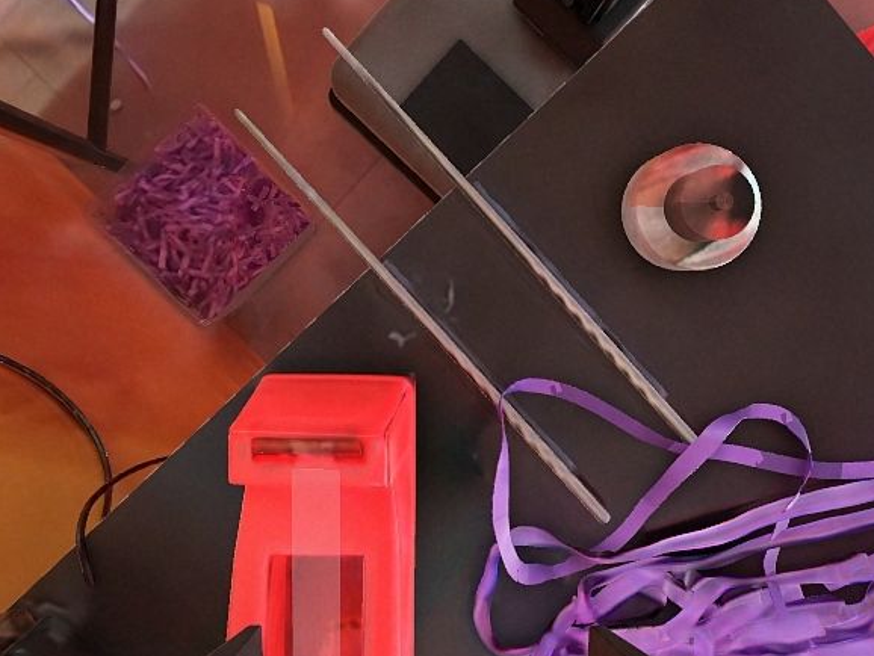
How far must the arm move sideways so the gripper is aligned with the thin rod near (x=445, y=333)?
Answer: Right by 1.1cm.
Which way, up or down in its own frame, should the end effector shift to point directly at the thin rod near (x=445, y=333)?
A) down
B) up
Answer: B
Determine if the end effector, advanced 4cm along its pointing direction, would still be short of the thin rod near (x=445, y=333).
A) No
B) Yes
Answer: B
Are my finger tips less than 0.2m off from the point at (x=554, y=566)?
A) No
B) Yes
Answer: B
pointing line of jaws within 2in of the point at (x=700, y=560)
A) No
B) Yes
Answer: A
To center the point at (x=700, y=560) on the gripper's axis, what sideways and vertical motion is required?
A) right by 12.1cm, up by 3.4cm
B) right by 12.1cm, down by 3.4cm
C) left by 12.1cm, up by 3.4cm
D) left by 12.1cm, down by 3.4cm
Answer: B
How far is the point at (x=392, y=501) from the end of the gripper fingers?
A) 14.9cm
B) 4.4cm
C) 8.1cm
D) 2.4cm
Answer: B
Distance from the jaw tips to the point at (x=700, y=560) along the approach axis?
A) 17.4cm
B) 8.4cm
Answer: B
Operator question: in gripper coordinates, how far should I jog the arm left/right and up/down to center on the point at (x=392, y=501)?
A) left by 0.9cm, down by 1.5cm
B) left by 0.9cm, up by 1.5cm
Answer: B
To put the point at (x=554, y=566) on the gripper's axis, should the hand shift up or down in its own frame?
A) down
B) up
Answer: A
